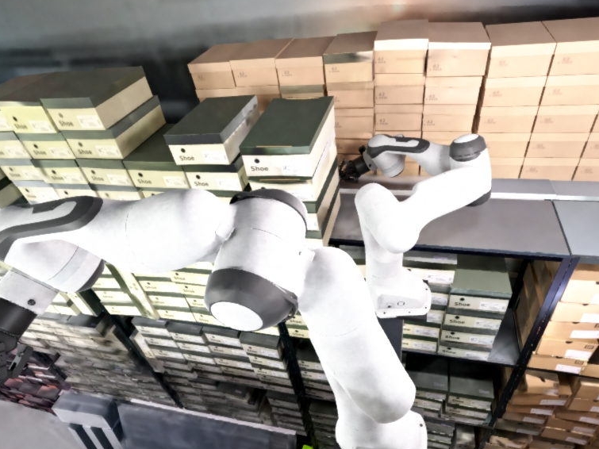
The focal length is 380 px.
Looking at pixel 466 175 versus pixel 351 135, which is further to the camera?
pixel 351 135

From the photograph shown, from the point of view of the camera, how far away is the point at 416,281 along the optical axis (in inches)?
46.38

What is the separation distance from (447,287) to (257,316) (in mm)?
1269

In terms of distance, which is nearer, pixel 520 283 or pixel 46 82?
pixel 46 82

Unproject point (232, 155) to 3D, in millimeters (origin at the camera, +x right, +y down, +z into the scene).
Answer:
(-235, -240, 1384)

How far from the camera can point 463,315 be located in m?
1.582

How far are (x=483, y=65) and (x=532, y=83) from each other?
0.634 ft

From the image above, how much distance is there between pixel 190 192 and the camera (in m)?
0.497

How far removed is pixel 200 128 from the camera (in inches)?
53.48

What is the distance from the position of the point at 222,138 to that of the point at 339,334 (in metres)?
0.939

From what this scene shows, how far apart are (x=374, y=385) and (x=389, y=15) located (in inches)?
111.08

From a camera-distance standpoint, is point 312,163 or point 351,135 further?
point 351,135

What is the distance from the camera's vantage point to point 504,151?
5.285 ft

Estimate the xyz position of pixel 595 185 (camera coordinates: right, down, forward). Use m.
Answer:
(1.243, -0.163, 1.563)

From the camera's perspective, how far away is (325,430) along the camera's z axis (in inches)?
104.20

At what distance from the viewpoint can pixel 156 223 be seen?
1.593 feet

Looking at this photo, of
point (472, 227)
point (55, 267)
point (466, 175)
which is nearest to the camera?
point (55, 267)

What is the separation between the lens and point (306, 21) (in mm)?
2949

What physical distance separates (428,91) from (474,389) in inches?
60.60

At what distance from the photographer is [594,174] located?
156.5 cm

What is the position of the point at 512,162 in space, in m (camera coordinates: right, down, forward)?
(0.921, -0.265, 1.627)

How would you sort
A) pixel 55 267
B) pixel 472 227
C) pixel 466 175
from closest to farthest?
pixel 55 267
pixel 466 175
pixel 472 227

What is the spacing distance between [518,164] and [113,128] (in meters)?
1.652
